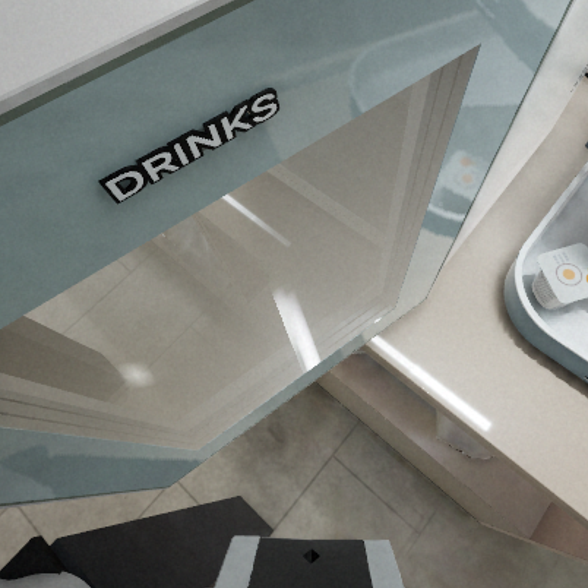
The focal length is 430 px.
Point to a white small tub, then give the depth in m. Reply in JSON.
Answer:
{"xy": [562, 271], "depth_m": 0.470}

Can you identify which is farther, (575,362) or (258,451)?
(258,451)

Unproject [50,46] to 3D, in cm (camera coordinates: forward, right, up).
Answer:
(9.5, -5.2, 5.3)

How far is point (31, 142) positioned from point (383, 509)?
4.441ft

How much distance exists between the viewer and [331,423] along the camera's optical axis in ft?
4.414

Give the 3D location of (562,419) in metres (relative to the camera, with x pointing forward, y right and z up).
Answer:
(0.472, 0.309, -0.144)

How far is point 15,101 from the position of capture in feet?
0.303

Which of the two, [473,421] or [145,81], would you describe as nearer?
[145,81]

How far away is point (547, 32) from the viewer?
0.635 feet

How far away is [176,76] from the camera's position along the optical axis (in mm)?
108

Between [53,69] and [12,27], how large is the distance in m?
0.018

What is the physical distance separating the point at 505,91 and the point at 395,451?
1.243 m

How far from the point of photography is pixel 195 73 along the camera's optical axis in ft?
0.361

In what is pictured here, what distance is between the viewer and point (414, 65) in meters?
0.156

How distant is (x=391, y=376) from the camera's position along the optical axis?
100.4cm

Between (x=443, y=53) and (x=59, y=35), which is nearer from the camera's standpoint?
(x=59, y=35)

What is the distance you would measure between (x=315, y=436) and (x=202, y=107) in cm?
131.7

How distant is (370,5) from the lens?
0.123m
